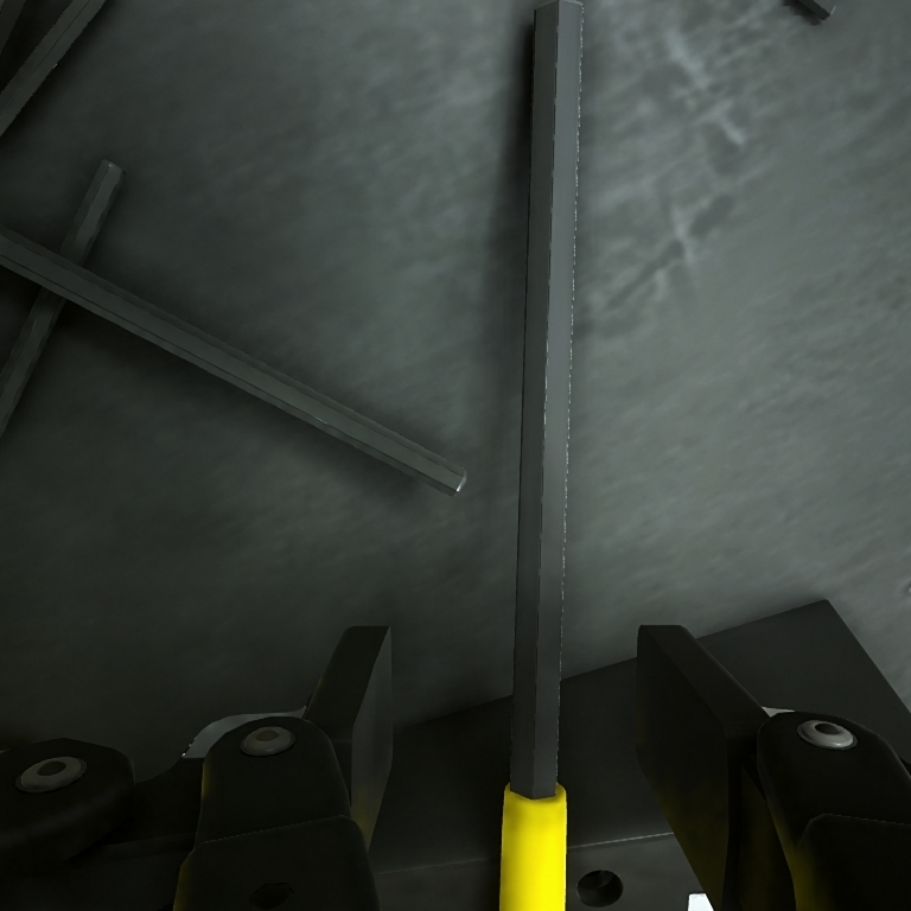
1. Estimate the sideways and vertical offset of the surface at (814, 346) from the gripper's line of sight. Measure in cm.
6.6 centimetres to the right, 5.6 centimetres up
2. What side-to-side motion aligns the claw with the surface at (421, 46) in cm?
1.5 centimetres to the left
3. How far do the fingertips need to slide left or right to match up with the surface at (240, 116) in cm?
4.5 centimetres to the left
